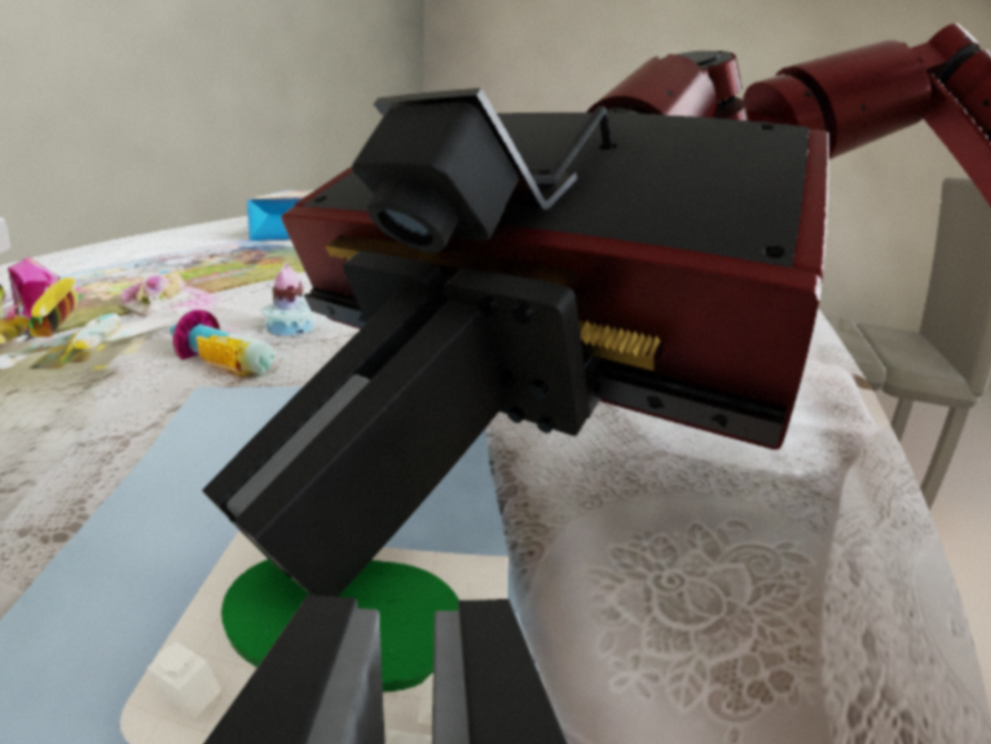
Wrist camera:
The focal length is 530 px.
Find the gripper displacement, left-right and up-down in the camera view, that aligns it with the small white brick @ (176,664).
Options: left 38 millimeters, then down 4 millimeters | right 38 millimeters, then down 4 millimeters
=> left 38 millimeters, then down 4 millimeters
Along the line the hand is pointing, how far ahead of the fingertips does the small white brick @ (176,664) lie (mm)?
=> 6 millimeters
